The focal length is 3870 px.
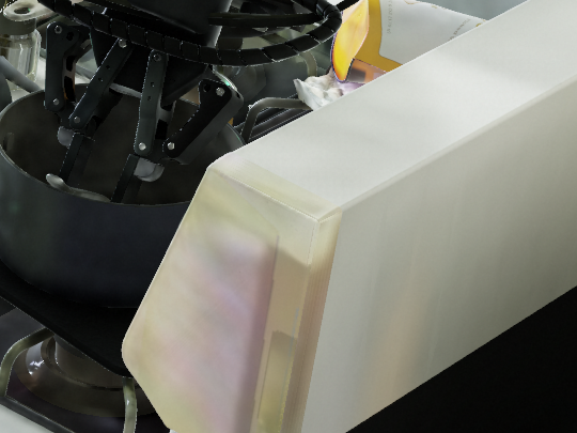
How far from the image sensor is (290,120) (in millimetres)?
2826

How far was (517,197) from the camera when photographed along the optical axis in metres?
2.329

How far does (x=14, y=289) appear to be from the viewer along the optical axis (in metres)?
2.448

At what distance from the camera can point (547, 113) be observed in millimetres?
2315

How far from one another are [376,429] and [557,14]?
0.294m

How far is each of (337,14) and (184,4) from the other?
9.7cm

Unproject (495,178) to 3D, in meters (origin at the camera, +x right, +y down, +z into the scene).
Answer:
(0.122, -0.023, 2.291)

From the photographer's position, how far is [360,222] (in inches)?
85.39

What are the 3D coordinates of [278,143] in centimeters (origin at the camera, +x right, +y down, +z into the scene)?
(-0.6, -4.1, 219.5)

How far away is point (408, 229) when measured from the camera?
222.3cm

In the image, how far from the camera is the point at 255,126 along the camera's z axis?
2795 millimetres

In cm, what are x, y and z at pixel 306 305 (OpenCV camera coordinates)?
(1.0, 4.9, 215.7)

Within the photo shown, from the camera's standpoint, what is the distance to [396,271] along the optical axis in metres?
2.233

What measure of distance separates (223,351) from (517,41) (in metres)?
0.298

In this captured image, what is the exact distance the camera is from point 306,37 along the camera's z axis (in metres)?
2.438
